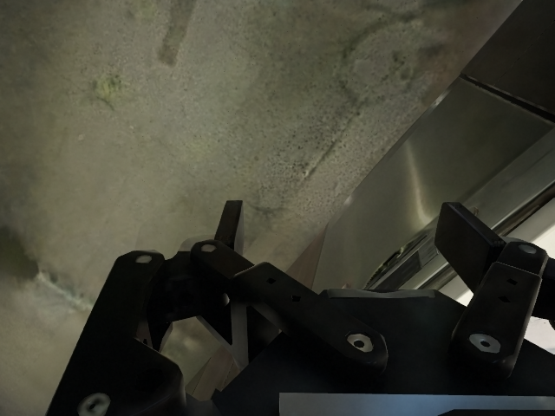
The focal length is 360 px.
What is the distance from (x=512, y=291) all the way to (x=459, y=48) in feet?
3.919

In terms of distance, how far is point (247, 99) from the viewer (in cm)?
127.9

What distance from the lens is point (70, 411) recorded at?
64 millimetres

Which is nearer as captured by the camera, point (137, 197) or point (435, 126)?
point (435, 126)

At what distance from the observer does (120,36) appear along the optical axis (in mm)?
1293

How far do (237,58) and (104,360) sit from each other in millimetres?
1279

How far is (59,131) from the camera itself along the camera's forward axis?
1.524 metres

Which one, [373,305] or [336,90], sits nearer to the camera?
[373,305]

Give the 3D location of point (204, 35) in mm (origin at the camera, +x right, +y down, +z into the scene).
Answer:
(-247, -584, 1222)

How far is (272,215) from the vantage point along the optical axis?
1.451 meters

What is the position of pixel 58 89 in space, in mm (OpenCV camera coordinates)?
(-872, -471, 1441)

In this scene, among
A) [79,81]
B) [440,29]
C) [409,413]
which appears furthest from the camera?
[79,81]

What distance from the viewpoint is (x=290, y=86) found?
122.6 cm

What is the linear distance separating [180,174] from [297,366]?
146.1 cm

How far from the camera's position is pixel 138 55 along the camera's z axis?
130.5 cm

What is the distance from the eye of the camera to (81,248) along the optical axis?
5.851 ft

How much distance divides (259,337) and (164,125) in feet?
4.633
